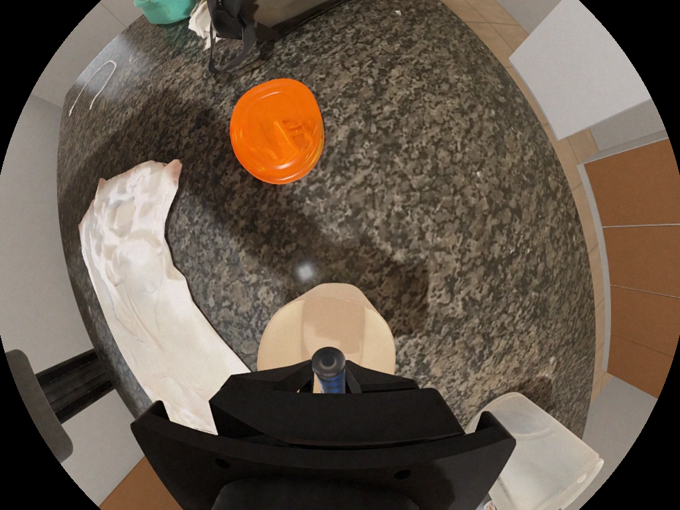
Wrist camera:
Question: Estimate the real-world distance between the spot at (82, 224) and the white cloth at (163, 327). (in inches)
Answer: Just about 10.1 in.

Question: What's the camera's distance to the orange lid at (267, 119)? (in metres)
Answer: Its depth is about 0.222 m.

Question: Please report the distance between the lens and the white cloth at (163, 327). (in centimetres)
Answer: 23.5 cm.

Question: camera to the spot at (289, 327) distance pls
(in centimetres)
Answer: I'd estimate 19.7 cm.

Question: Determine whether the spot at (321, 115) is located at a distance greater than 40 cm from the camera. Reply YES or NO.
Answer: NO

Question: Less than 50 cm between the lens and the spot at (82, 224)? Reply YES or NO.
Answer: YES

